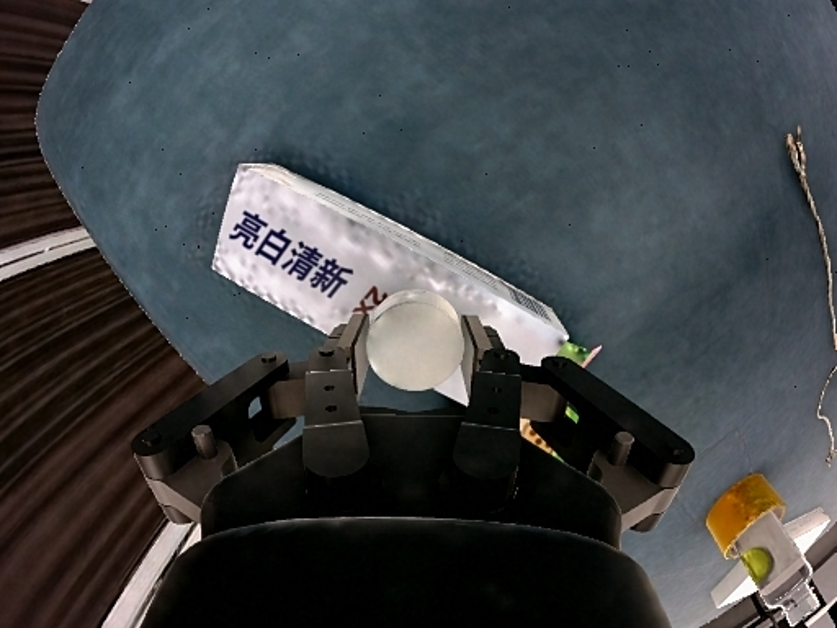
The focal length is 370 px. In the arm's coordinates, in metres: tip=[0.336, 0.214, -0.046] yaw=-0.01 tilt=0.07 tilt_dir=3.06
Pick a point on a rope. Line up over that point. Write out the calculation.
Rope: pixel (805, 187)
Where the gripper would land: (419, 318)
Error right in the image ≈ 0.302 m
Error up in the image ≈ 0.108 m
Image right, in the arm's axes = (cos(yaw), sin(yaw)) = (cos(-0.01), sin(-0.01)) = (1.000, -0.010)
Image up, in the arm's axes = (-sin(yaw), cos(yaw)) = (0.010, 1.000)
Move = error right * image right + error up * image up = 0.302 * (1.000, -0.010) + 0.108 * (0.010, 1.000) = (0.303, 0.105) m
Target = tip + move = (0.336, 0.214) + (0.303, 0.105) = (0.639, 0.319) m
Distance to move = sqrt(0.303^2 + 0.105^2) = 0.321 m
Lined up before the move (within 0.02 m)? 0.321 >= 0.02, so no
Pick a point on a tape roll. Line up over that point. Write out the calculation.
Tape roll: pixel (726, 511)
Where the gripper would land: (419, 318)
Error right in the image ≈ 0.331 m
Error up in the image ≈ -0.216 m
Image right, in the arm's axes = (cos(yaw), sin(yaw)) = (cos(-0.01), sin(-0.01)) = (1.000, -0.010)
Image up, in the arm's axes = (-sin(yaw), cos(yaw)) = (0.010, 1.000)
Move = error right * image right + error up * image up = 0.331 * (1.000, -0.010) + (-0.216) * (0.010, 1.000) = (0.329, -0.219) m
Target = tip + move = (0.336, 0.214) + (0.329, -0.219) = (0.665, -0.005) m
Distance to move = sqrt(0.329^2 + (-0.219)^2) = 0.395 m
Lined up before the move (within 0.02 m)? 0.395 >= 0.02, so no
